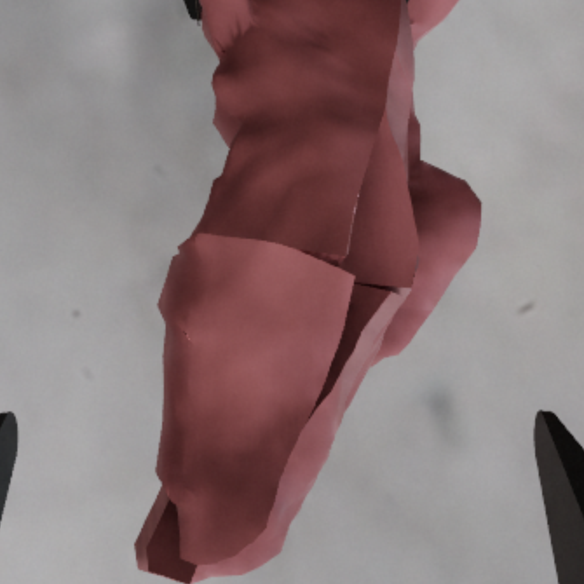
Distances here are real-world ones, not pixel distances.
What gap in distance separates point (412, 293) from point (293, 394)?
0.143 feet

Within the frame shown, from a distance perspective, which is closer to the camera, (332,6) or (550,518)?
(550,518)

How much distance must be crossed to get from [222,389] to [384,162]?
41mm

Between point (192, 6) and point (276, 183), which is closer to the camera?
point (276, 183)

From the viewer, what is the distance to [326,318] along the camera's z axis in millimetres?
141

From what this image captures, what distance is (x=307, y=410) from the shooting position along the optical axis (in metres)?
0.145

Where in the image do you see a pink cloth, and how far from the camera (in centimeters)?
[354, 224], 15.1 centimeters

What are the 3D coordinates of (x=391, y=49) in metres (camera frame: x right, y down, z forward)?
(0.015, -0.037, 0.153)

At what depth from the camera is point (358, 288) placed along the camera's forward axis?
149 millimetres

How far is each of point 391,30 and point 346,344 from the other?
48mm

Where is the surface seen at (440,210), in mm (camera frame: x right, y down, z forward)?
(25, -14, 173)

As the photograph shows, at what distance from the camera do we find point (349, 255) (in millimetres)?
149

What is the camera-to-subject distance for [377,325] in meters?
0.152

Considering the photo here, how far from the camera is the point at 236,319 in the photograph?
0.139m

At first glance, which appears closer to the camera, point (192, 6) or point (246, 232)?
point (246, 232)

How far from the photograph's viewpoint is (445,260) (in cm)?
17.6

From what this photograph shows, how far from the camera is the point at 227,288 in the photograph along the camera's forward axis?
13.9 centimetres
